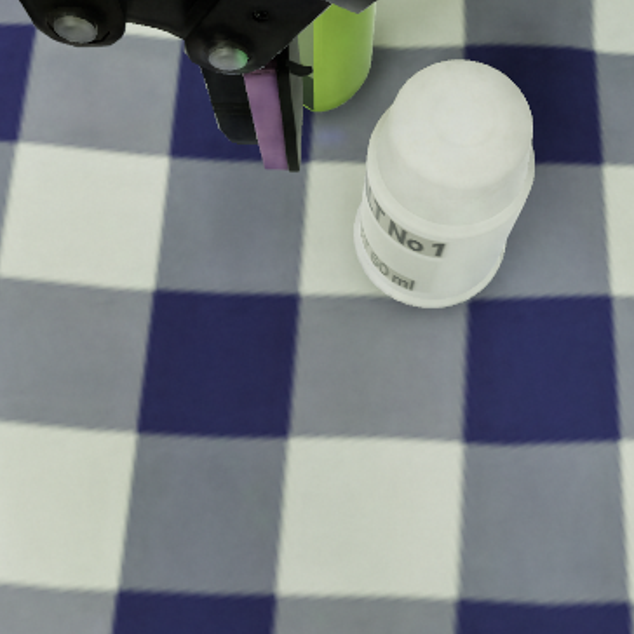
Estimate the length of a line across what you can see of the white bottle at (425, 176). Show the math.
Physical span ≈ 3.8 cm
Edge pixels: (367, 153), (518, 213)
Span in pixels = √((518 − 367)² + (213 − 153)²) = 162 px
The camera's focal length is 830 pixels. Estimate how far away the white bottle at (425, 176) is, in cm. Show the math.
Distance = focal length × physical span / span in pixels = 830 × 3.8 / 162 = 19.5 cm
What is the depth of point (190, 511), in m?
0.220
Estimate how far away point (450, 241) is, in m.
0.192
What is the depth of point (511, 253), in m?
0.243
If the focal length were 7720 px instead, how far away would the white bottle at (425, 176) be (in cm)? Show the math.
Distance = focal length × physical span / span in pixels = 7720 × 3.8 / 162 = 181.1 cm
